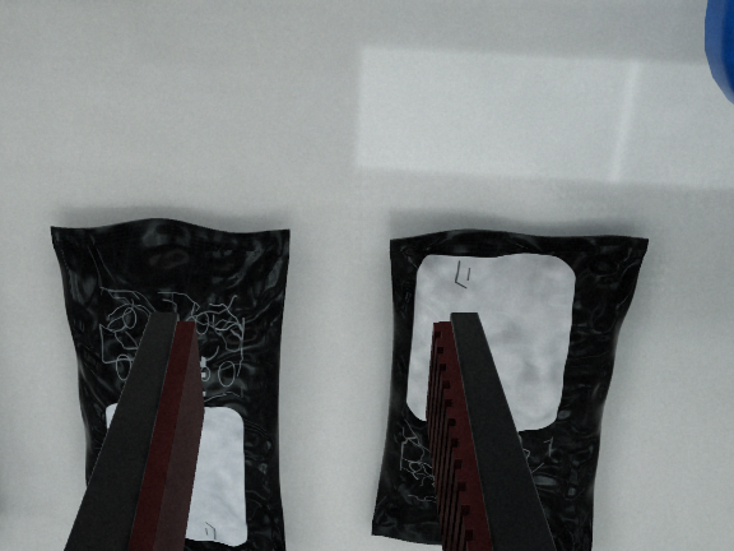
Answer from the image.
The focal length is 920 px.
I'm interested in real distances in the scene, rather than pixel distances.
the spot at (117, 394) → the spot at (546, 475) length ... 14.8 cm
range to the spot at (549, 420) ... 30.9 cm
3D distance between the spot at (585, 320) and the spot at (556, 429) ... 4.1 cm
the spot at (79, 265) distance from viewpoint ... 29.4 cm
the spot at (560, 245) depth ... 29.4 cm
